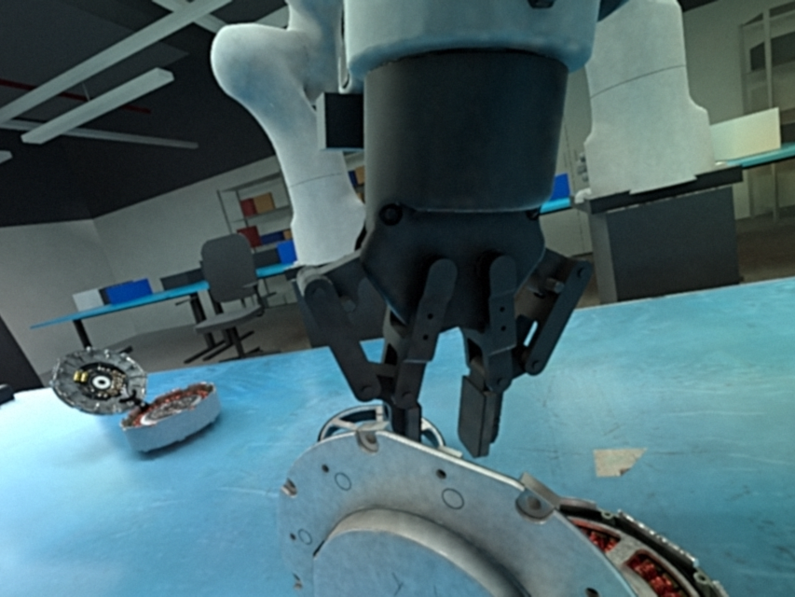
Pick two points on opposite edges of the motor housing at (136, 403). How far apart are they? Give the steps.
Real size ≈ 17.4 cm
Edges: (52, 375), (204, 426)
Size in the image = √((204 - 52)² + (426 - 375)²) = 160 px
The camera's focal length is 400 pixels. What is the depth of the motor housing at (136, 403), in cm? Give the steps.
Distance from the camera = focal length × real size / size in the image = 400 × 17.4 / 160 = 43.5 cm
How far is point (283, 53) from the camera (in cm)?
61.6
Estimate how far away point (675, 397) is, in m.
0.282
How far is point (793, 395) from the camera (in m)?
0.254
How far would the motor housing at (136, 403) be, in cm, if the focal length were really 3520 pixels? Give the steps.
Distance from the camera = focal length × real size / size in the image = 3520 × 17.4 / 160 = 382.8 cm
